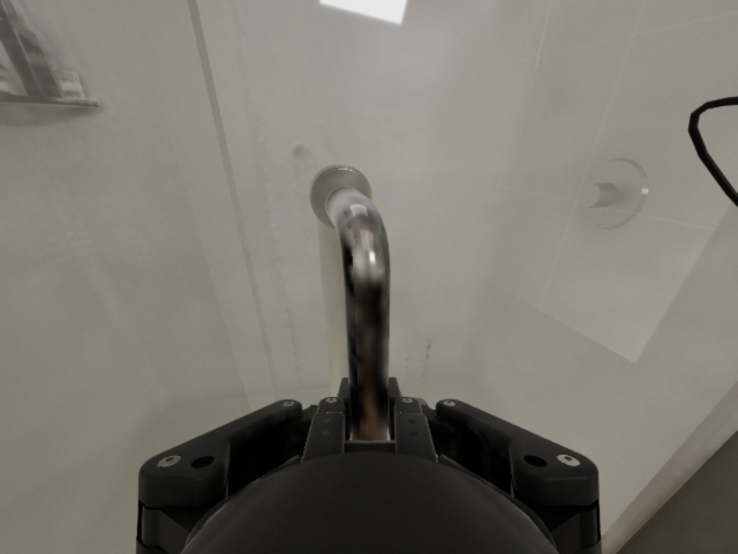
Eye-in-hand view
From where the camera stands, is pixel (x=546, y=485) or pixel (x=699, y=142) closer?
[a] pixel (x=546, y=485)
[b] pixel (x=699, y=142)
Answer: [a] pixel (x=546, y=485)
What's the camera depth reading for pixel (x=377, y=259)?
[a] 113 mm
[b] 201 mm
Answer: [a] 113 mm
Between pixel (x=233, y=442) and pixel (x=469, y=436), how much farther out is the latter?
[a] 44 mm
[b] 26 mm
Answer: [b] 26 mm
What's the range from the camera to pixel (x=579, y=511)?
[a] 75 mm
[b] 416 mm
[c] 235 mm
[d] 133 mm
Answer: [a] 75 mm
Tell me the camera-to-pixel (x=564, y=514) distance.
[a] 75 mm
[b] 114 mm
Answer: [a] 75 mm
